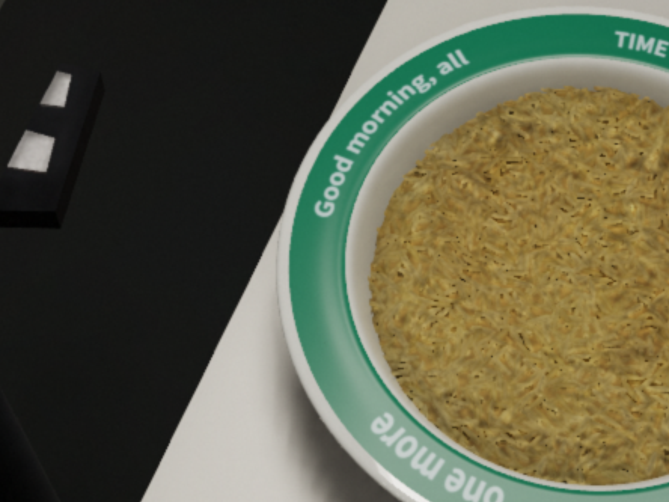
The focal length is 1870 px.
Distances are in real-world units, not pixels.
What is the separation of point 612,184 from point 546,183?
1.8cm

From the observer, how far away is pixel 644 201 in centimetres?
52.4

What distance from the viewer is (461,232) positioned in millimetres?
523

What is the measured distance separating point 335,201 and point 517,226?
52mm

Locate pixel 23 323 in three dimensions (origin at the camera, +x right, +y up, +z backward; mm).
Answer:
(-228, -53, -1363)

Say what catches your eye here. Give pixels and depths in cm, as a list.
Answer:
- green-rimmed bowl (424, 76): 53.2 cm

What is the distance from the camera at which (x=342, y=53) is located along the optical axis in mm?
1462

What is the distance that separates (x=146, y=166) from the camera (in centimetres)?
142.1

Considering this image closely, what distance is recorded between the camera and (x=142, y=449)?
1317mm

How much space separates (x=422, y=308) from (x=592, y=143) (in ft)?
0.230

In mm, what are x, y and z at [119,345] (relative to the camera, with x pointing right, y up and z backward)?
(-156, -69, -1353)

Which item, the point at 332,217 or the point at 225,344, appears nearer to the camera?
the point at 332,217

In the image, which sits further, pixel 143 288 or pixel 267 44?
pixel 267 44

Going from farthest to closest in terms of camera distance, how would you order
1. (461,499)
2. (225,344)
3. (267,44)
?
1. (267,44)
2. (225,344)
3. (461,499)

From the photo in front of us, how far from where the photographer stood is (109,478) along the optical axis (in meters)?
1.307

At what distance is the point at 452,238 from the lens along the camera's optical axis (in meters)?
0.520

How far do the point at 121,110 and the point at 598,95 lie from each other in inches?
36.97

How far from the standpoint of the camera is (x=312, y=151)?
20.57 inches
